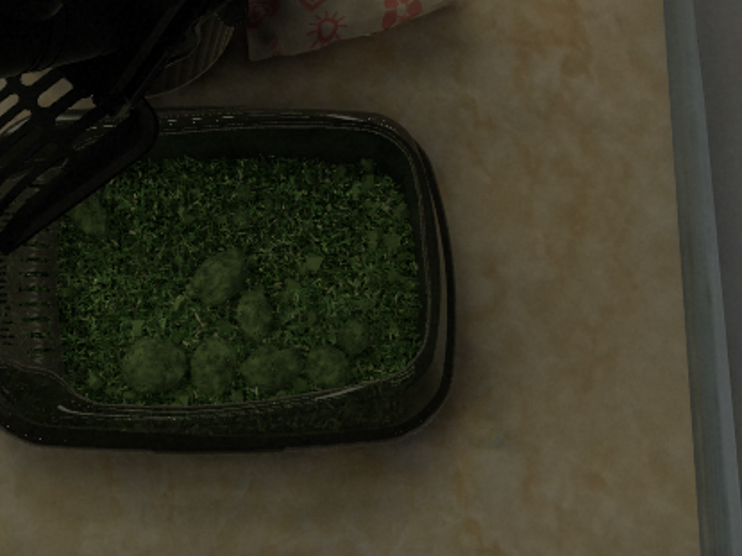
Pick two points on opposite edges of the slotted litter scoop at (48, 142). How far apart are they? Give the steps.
True size ≈ 7.4 cm
Opposite edges: (5, 84), (87, 196)
Size in the image = √((87 − 5)² + (196 − 84)²) = 139 px
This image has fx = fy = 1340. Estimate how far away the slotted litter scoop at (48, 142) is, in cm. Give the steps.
Distance = focal length × true size ÷ size in the image = 1340 × 7.4 ÷ 139 = 71.3 cm
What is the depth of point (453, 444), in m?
1.021
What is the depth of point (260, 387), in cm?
100.3
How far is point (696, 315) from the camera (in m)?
1.088
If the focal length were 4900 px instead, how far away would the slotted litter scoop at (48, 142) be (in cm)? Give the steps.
Distance = focal length × true size ÷ size in the image = 4900 × 7.4 ÷ 139 = 260.9 cm
